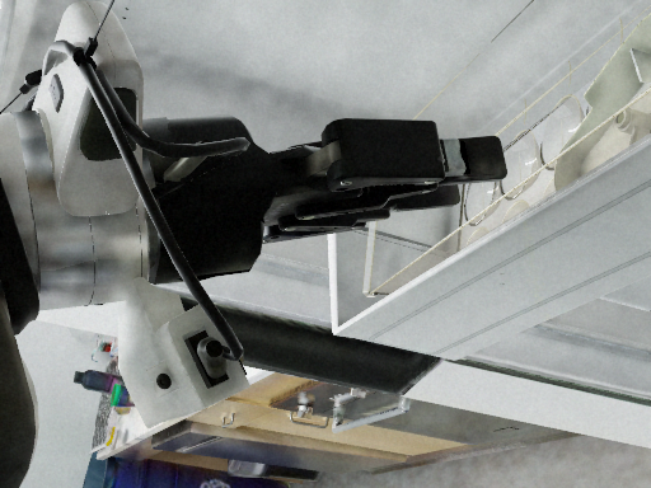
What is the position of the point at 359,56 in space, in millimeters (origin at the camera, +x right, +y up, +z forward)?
(22, 123, 763)

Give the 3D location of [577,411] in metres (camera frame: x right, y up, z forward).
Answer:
(0.364, -0.241, 1.678)

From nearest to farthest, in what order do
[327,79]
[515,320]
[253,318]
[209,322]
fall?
[209,322], [515,320], [327,79], [253,318]

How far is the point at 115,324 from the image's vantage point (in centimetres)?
155.7

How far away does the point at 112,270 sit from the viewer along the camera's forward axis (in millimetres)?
494

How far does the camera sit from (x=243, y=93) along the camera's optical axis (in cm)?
81.6

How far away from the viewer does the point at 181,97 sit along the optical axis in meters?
0.801

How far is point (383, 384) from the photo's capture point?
4.598 ft

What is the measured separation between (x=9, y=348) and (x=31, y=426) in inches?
1.29

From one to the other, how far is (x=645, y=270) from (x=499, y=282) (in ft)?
0.267

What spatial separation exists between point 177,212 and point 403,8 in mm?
262

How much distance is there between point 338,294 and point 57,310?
2.745ft

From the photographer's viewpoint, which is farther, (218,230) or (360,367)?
(360,367)

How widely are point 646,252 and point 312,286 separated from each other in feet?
2.839

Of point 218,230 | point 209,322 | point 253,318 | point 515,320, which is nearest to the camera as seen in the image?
point 209,322

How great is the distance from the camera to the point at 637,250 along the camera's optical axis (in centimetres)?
55.6

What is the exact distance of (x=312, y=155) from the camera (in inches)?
20.32

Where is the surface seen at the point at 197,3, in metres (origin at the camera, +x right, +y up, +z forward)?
(-0.080, 0.150, 0.726)

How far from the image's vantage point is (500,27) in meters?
0.706

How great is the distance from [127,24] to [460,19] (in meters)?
0.219

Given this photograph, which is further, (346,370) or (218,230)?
(346,370)

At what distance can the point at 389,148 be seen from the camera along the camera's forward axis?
508 millimetres

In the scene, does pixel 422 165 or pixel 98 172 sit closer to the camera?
pixel 98 172
